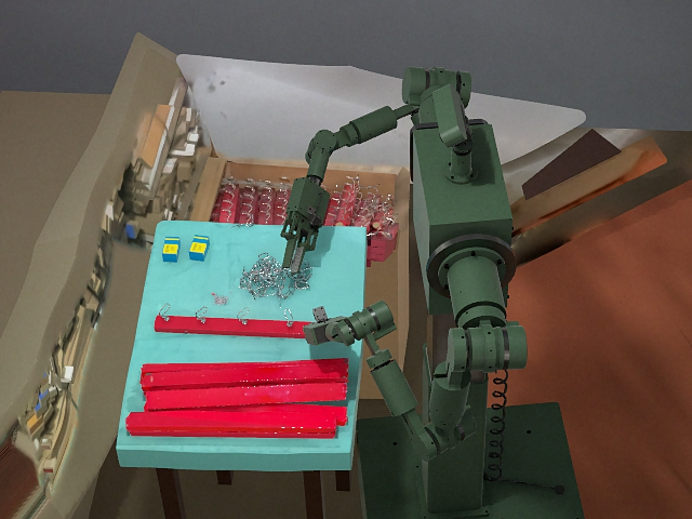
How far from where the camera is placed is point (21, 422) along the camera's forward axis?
3897 millimetres

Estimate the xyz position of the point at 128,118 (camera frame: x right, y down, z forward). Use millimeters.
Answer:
(-636, -412, 4766)

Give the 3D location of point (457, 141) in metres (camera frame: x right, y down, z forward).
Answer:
(0.228, -0.242, 3.335)

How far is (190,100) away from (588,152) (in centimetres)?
126.8

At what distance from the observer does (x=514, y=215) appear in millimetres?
5048

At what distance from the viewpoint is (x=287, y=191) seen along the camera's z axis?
185.34 inches

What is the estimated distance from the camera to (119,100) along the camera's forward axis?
4.923 meters

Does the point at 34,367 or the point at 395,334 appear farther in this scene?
the point at 395,334

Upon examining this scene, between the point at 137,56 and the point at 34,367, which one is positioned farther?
the point at 137,56

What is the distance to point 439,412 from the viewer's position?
343.0cm

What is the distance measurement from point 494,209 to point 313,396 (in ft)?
2.075

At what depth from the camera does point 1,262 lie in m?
4.743

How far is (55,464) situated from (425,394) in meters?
0.927

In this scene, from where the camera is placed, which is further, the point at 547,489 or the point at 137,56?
the point at 137,56

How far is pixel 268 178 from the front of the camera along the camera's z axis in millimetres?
4814

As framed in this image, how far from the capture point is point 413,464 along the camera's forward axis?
443.8cm

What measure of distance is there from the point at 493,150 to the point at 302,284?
0.681m
